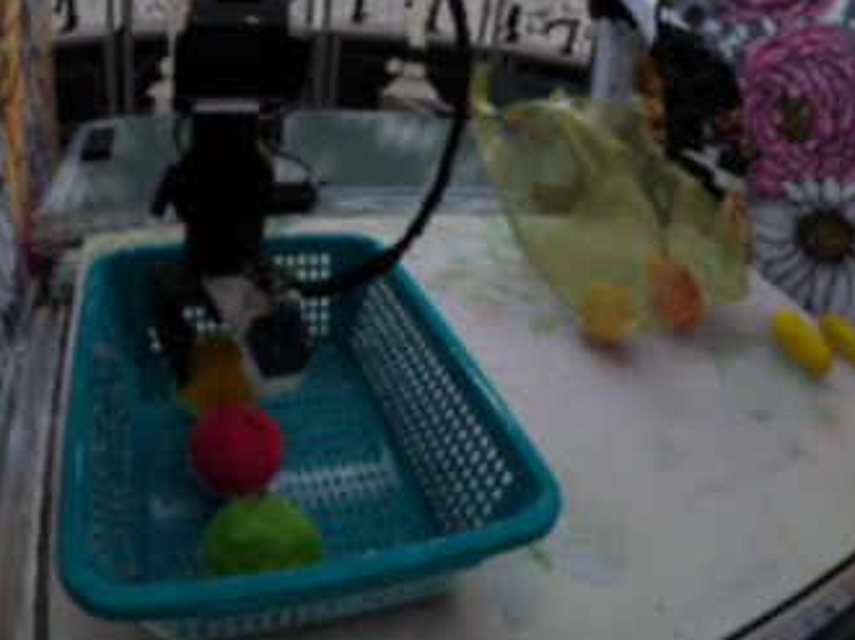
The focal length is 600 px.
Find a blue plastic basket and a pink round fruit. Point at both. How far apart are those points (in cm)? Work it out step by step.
Blue plastic basket: at (294, 594), depth ~ 24.8 cm
Pink round fruit: at (244, 462), depth ~ 38.0 cm
Gap in the image plane ~ 5.9 cm
Depth gap = 38.0 - 24.8 = 13.2 cm
Distance = sqrt(gap in the image plane**2 + depth gap**2) = sqrt(5.9**2 + 13.2**2) = 14.5 cm
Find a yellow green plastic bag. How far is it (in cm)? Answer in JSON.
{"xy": [584, 205], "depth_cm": 57.2}
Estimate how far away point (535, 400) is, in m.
0.540
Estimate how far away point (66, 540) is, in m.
0.252
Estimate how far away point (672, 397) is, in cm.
56.5
